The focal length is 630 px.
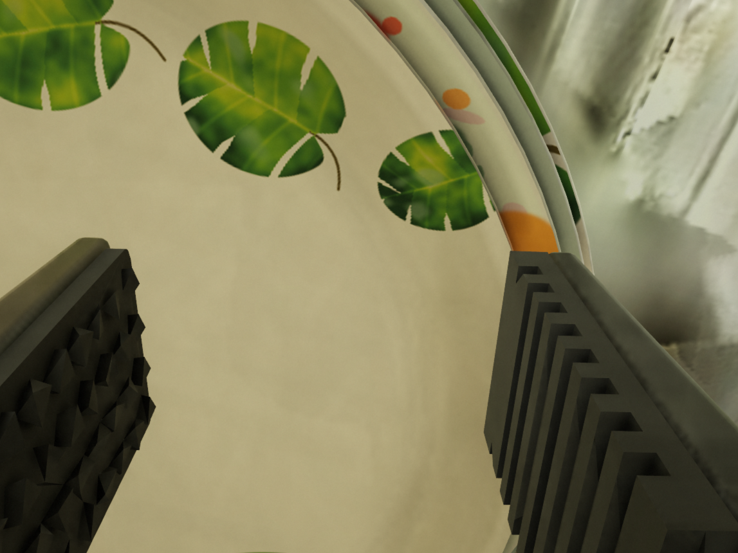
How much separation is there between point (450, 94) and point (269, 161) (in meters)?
0.045

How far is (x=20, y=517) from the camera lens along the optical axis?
0.143 ft

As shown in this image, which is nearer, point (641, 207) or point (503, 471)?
point (503, 471)

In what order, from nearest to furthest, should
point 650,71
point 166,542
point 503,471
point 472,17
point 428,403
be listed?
1. point 503,471
2. point 472,17
3. point 650,71
4. point 428,403
5. point 166,542

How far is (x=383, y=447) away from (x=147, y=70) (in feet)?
0.390

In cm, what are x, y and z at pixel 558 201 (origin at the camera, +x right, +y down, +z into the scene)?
(4.2, -1.6, 13.8)

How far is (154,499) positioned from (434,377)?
9.4 cm

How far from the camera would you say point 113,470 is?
0.200 feet

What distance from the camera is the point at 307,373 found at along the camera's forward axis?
0.565 feet

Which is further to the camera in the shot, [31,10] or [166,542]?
[166,542]

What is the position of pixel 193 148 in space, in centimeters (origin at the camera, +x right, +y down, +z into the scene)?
(-4.0, -2.9, 14.5)

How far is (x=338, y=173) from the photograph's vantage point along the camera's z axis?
0.484ft

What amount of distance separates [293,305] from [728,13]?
0.396ft

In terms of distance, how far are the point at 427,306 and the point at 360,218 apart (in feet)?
0.095

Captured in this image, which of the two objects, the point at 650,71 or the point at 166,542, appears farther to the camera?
the point at 166,542

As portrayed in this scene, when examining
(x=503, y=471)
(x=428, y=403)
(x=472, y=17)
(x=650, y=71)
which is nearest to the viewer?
(x=503, y=471)

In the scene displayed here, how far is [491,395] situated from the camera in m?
0.073

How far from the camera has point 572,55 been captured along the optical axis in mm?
145

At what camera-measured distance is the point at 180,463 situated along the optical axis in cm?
18.4

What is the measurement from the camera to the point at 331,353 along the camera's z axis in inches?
6.69

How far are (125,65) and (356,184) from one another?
5.7 centimetres

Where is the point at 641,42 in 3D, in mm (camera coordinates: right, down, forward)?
(61, -53, 142)

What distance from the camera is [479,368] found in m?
0.163
